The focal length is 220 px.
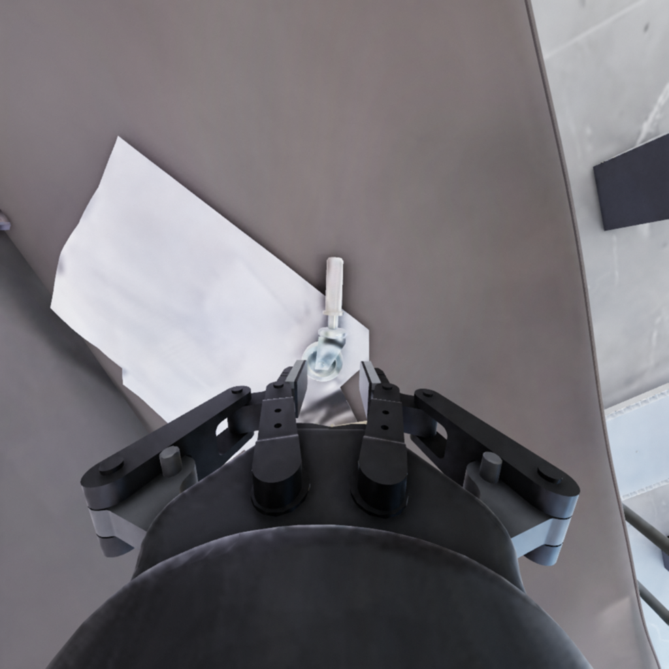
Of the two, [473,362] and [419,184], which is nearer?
[419,184]

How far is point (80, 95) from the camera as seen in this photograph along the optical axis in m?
0.20

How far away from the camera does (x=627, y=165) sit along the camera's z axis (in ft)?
1.40

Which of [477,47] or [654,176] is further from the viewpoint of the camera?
[654,176]

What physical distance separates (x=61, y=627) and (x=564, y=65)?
1061 millimetres

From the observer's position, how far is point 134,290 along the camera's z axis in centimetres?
22.6

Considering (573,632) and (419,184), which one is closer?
(419,184)

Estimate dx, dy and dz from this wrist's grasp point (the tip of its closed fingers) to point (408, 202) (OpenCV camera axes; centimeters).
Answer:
(6.6, -14.4, 4.3)

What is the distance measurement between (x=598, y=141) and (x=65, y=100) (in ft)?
2.81

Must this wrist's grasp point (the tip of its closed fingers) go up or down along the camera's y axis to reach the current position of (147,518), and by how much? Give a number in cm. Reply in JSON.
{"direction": "down", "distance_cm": 1.8}

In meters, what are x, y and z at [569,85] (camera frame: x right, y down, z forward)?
(0.467, -0.496, 0.445)

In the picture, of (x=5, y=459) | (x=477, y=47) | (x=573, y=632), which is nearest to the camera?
(x=477, y=47)

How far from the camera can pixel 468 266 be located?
20.6cm

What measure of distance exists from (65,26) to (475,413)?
506mm

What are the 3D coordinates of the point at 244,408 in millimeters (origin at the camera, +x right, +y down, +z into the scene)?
(-41, 34, 103)

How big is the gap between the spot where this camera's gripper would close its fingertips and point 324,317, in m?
0.08

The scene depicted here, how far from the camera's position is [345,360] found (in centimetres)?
23.5

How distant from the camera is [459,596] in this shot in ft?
0.07

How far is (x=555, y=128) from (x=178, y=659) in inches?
12.21

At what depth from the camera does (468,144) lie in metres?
0.18

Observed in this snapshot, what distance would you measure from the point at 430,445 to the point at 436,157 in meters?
0.22

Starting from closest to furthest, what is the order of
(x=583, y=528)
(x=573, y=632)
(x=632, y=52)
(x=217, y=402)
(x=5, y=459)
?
(x=217, y=402) → (x=5, y=459) → (x=583, y=528) → (x=573, y=632) → (x=632, y=52)

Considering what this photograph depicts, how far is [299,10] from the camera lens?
0.550ft

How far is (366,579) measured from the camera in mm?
21

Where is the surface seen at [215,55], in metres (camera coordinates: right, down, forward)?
(-0.095, -0.223, 0.179)

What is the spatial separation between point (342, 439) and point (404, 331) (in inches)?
6.64

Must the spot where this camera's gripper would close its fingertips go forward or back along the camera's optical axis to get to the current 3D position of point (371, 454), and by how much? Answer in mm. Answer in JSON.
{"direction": "back", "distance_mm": 93}
